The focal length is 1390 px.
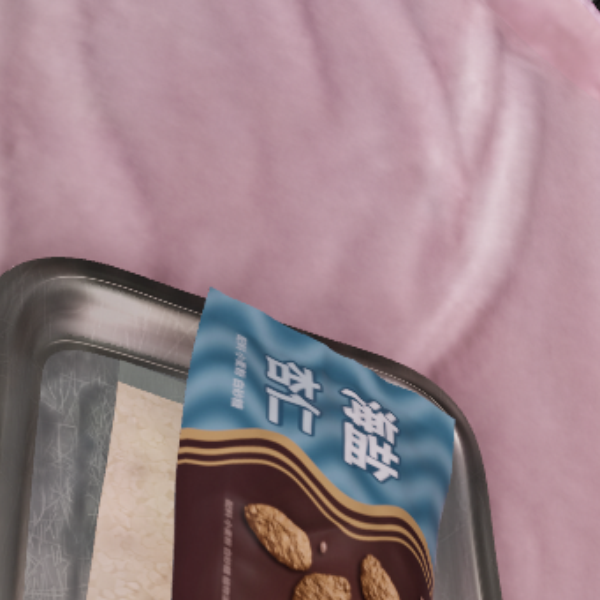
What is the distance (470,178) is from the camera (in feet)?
2.093

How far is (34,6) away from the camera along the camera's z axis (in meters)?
0.555

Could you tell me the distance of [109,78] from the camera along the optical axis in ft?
1.802

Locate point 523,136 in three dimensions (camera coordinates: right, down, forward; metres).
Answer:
(0.107, -0.078, 0.672)

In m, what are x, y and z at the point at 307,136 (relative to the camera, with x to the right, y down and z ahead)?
(0.003, -0.068, 0.596)

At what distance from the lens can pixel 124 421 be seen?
0.440m

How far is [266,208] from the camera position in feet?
1.817

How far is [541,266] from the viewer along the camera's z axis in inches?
24.48

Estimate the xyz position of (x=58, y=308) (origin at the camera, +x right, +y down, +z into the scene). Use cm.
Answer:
(-7.7, 0.3, 45.3)

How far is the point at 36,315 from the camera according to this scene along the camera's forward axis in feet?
1.461

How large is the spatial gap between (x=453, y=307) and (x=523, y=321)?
0.040 m

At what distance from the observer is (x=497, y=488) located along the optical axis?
52.3 centimetres

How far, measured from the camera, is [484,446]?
21.00 inches

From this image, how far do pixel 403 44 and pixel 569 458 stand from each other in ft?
0.747
